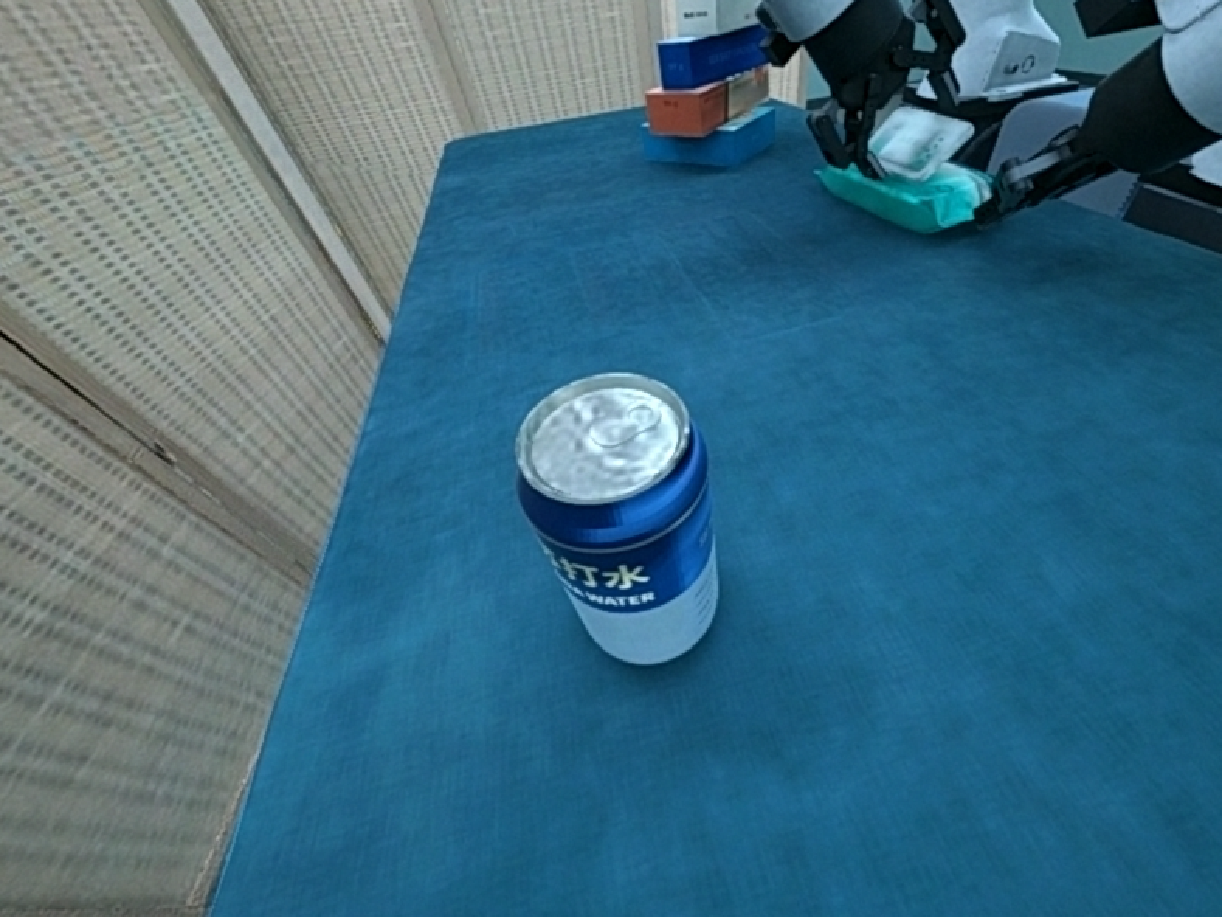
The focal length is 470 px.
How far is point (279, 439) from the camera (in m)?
0.890
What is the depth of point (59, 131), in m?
0.601
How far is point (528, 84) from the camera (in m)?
1.283
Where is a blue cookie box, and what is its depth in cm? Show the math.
Pixel: (751, 135)
Edge pixels: (643, 151), (775, 133)
Span in the image = sqrt((775 - 643)^2 + (151 - 133)^2) = 133 px
Physical span ≈ 21.3 cm
Depth = focal length * physical span / span in the image = 470 * 21.3 / 133 = 75.3 cm
